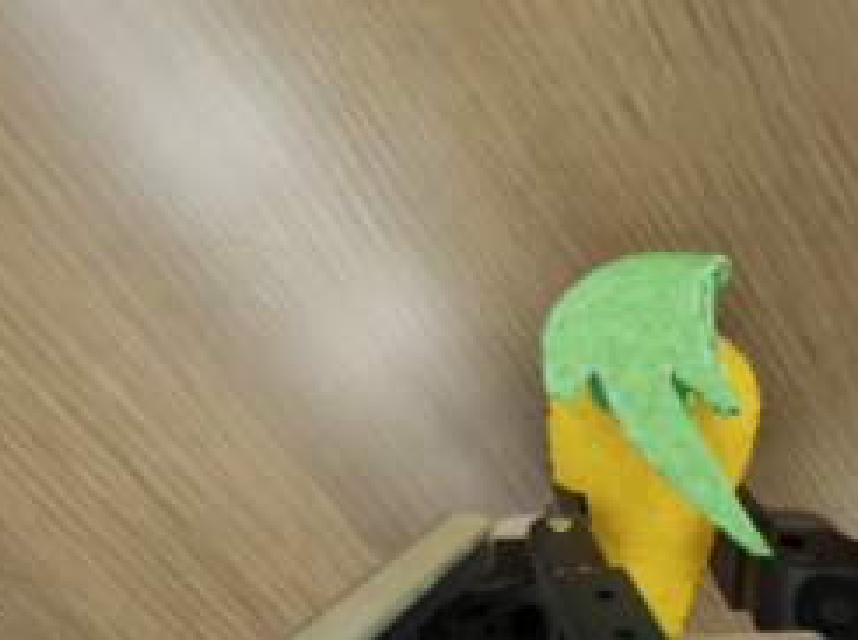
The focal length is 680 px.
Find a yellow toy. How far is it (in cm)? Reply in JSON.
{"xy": [663, 449], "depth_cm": 10.0}
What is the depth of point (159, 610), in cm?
18.7
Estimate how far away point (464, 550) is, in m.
0.111
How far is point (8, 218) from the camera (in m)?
0.155
